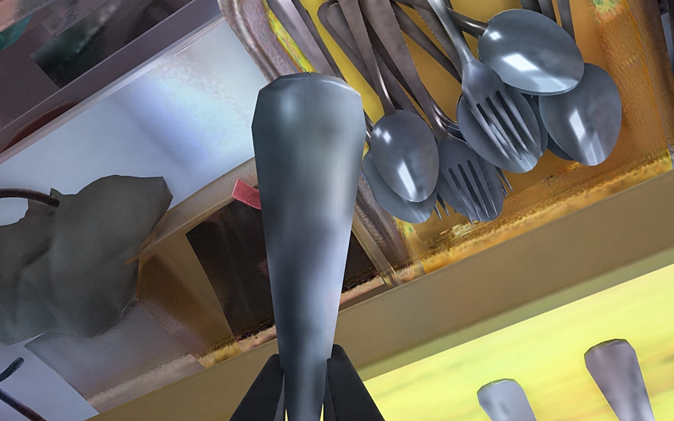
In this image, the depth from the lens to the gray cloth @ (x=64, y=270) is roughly 15.6 in.
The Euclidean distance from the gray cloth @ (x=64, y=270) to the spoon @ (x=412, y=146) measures 10.7 in.
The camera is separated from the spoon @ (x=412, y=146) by 14.8 in.
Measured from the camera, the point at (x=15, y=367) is 18.6 in away.
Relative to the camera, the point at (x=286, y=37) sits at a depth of 13.3 in.
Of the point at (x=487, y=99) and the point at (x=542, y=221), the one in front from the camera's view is the point at (x=487, y=99).
